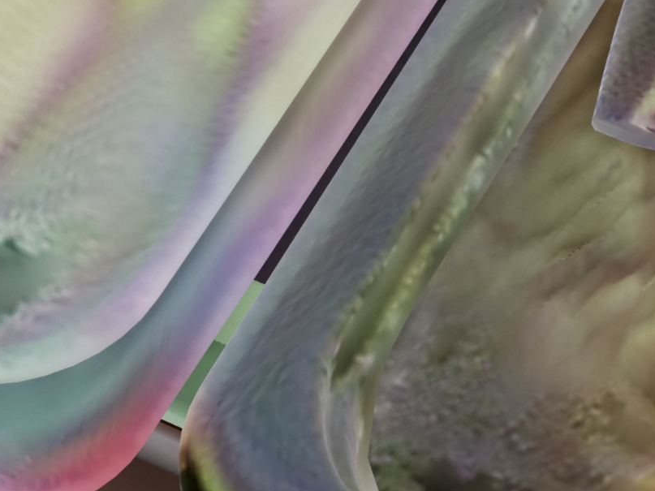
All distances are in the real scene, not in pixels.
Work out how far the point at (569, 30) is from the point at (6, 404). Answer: approx. 5.0 inches
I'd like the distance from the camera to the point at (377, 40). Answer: approx. 20.4 inches
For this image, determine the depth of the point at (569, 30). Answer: approx. 21.1 inches
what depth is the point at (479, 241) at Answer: approx. 20.2 inches
